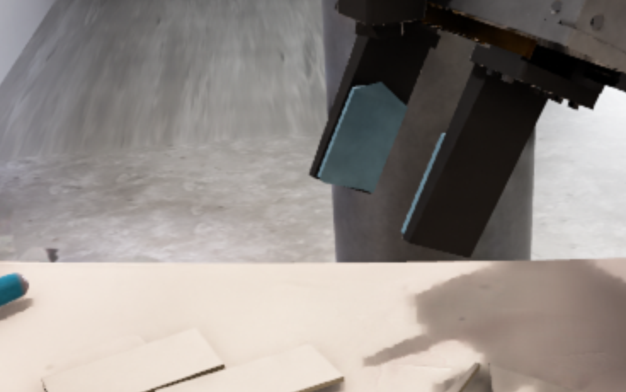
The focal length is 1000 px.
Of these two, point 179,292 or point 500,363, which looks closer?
point 500,363

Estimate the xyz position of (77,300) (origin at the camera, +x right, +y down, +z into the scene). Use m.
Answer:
(-0.120, 0.053, 0.511)

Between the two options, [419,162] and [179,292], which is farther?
[419,162]

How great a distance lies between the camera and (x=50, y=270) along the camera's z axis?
21.47 inches

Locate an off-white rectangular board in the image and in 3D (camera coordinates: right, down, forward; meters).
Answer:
(284, 368), at (-0.012, 0.074, 0.428)

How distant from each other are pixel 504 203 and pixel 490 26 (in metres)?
0.398

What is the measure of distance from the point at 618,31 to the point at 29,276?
0.354 meters

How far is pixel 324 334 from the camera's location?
1.507ft

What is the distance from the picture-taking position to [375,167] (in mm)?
410

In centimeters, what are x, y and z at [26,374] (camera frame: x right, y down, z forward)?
(-12.9, 8.0, 45.3)

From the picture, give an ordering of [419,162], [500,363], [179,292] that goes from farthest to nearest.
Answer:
[419,162]
[179,292]
[500,363]

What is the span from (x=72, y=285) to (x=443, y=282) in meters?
0.194

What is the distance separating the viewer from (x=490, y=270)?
0.497 metres

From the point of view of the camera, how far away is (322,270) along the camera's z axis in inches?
20.35

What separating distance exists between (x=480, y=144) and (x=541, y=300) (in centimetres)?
14.9

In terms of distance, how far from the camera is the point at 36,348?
47.2cm

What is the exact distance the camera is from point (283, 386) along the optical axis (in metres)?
0.415

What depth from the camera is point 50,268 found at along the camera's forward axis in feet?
1.795
